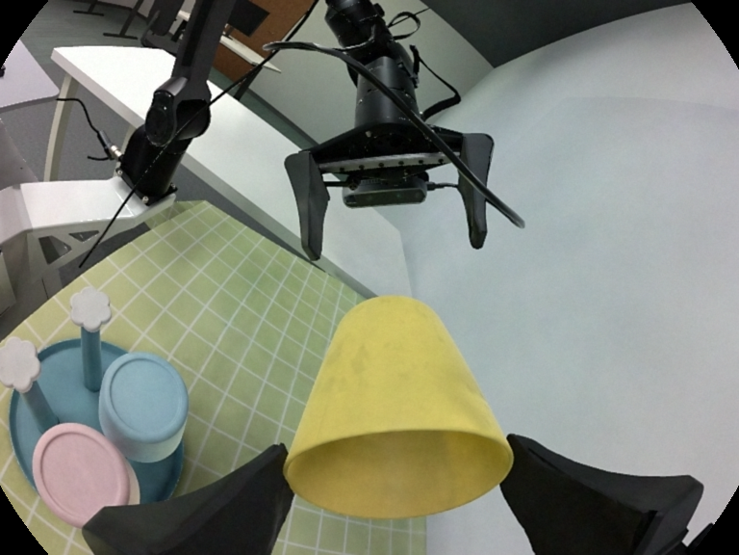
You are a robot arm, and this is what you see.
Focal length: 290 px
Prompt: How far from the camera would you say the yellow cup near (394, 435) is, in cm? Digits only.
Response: 13.0

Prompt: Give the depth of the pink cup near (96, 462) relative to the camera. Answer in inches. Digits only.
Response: 3.1

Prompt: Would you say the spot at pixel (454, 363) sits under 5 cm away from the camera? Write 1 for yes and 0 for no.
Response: 0

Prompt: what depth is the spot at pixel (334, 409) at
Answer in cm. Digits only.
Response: 7.4

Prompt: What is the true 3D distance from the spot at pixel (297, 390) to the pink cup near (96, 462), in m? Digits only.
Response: 0.308

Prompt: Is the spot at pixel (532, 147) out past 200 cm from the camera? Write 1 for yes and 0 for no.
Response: 0

